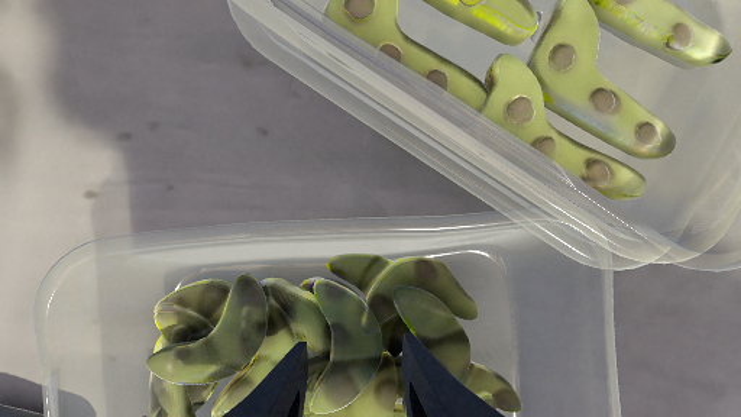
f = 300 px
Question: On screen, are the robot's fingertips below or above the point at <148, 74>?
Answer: In the image, the robot's fingertips are below the point at <148, 74>.

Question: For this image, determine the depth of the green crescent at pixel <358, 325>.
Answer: Depth: 0.114 metres.

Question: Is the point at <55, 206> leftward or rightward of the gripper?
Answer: Easy: left.

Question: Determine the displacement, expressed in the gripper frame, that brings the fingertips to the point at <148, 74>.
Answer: It's 0.097 metres to the left, 0.097 metres up and 0.072 metres forward.

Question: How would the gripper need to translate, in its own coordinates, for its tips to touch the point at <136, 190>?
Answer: Move the gripper 0.101 metres to the left, 0.046 metres up and 0.054 metres forward.

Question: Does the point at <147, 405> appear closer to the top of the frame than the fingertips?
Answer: No.

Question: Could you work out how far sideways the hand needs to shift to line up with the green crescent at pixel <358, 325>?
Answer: Looks like 0.001 metres to the right.

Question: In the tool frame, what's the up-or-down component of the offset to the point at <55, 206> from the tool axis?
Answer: Just 0.039 metres up.

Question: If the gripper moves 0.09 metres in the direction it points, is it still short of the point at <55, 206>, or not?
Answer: No

